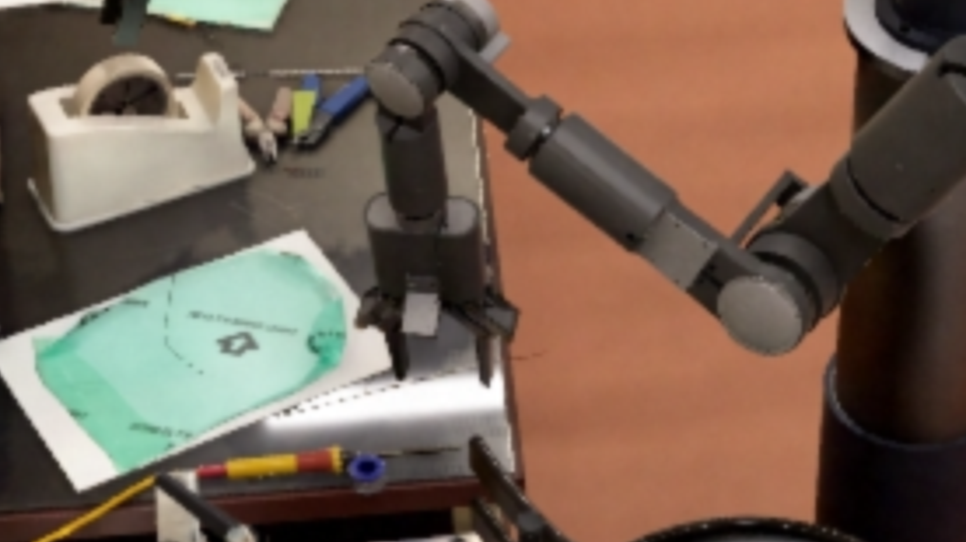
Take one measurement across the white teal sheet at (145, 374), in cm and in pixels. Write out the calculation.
Real size ≈ 30.6 cm
Edge pixels: (31, 420), (353, 292)
Size in pixels = √((353 − 31)² + (420 − 292)²) = 347 px
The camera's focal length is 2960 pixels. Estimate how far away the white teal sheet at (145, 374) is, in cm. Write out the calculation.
Depth = focal length × real size ÷ size in pixels = 2960 × 30.6 ÷ 347 = 261.0 cm
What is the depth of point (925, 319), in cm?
268.8
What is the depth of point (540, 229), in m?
4.191
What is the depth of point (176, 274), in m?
2.647
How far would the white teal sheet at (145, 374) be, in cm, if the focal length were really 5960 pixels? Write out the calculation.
Depth = focal length × real size ÷ size in pixels = 5960 × 30.6 ÷ 347 = 525.6 cm
